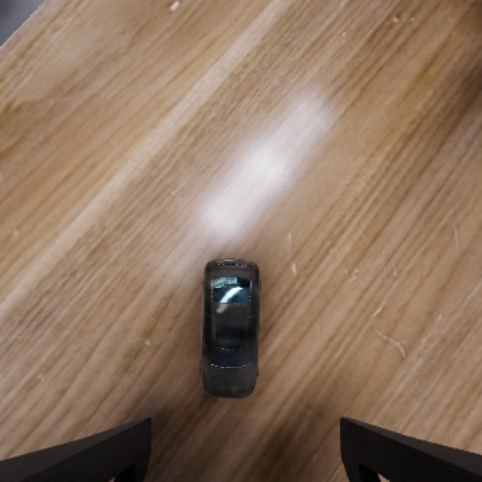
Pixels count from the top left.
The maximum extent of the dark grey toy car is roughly 72 mm.
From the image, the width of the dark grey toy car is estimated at 30 mm.
